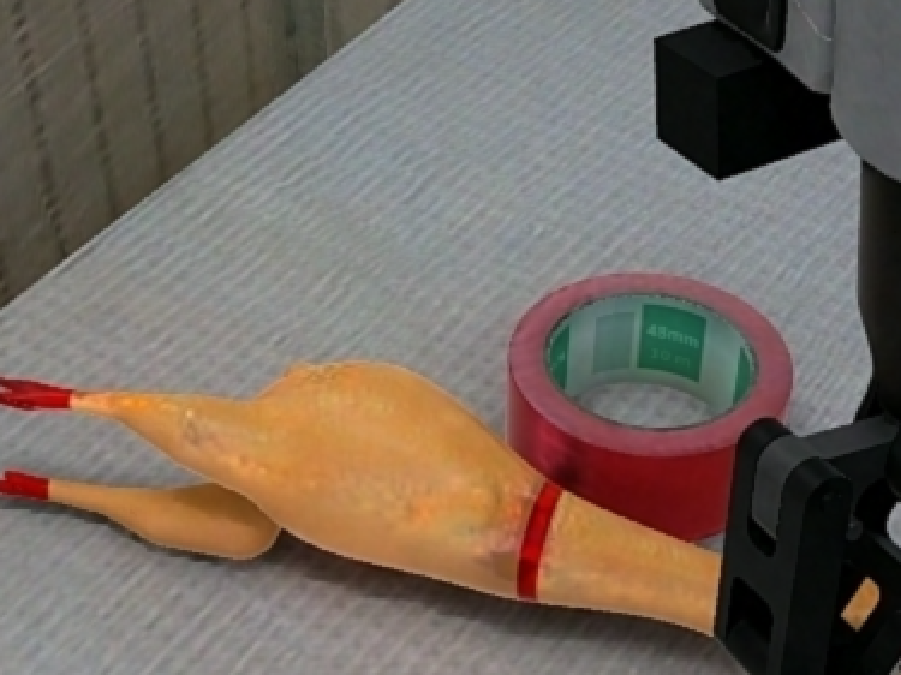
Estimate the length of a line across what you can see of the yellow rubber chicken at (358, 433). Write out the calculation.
True size ≈ 6.5 cm
Opposite edges: (339, 554), (370, 362)
Size in the image = sqrt((370 - 339)^2 + (554 - 362)^2) = 194 px
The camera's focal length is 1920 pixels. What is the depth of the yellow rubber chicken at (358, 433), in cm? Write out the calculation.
Distance = focal length * true size / size in the image = 1920 * 6.5 / 194 = 64.3 cm
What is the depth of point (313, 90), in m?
0.909
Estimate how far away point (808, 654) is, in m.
0.403
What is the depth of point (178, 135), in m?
1.289
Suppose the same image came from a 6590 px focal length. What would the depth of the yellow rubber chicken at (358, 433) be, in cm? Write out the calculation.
Distance = focal length * true size / size in the image = 6590 * 6.5 / 194 = 220.8 cm
